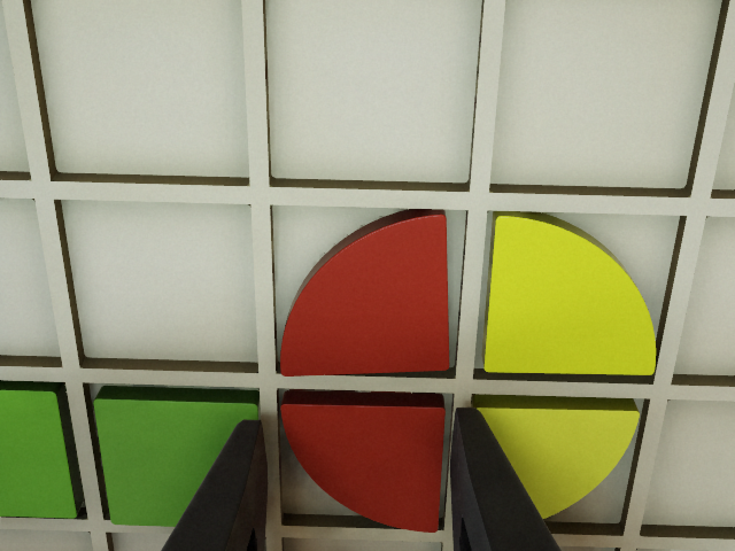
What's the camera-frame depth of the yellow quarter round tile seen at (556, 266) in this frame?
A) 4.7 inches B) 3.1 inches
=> A
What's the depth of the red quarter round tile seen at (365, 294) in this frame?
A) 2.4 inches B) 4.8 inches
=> B
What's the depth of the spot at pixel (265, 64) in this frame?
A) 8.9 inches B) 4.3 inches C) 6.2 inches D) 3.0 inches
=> B
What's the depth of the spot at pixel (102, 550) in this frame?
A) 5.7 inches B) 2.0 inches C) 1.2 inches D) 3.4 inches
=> A
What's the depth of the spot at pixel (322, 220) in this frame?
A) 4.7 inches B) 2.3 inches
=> A
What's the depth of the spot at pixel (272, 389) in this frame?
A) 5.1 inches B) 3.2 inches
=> A
